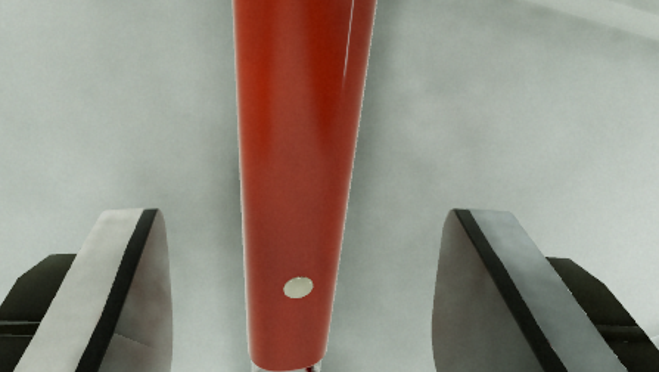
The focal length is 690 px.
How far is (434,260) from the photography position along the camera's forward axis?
0.142 meters

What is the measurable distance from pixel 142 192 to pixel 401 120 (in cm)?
4.9

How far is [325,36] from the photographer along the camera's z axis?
8.1 cm

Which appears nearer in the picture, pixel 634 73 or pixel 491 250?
pixel 491 250

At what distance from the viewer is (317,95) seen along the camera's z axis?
0.280 feet

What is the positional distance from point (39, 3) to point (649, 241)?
12.7 centimetres

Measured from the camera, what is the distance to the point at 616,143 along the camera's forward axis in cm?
13.6

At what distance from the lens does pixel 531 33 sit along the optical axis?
12.1 centimetres

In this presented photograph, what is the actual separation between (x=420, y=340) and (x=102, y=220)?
9.6cm

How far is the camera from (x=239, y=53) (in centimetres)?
8.3

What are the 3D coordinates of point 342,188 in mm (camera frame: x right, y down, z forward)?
(2, 0, 97)

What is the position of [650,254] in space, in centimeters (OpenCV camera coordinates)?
(6.7, 1.4, 15.1)

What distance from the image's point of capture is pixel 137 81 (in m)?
0.114

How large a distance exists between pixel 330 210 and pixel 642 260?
0.086 meters

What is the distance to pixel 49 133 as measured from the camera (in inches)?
4.54

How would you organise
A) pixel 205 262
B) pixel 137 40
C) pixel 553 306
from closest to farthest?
pixel 553 306
pixel 137 40
pixel 205 262

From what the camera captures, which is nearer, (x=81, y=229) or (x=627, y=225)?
(x=81, y=229)

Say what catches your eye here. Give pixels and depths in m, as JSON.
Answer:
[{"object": "red handled utensil", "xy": [301, 84], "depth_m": 0.084}]
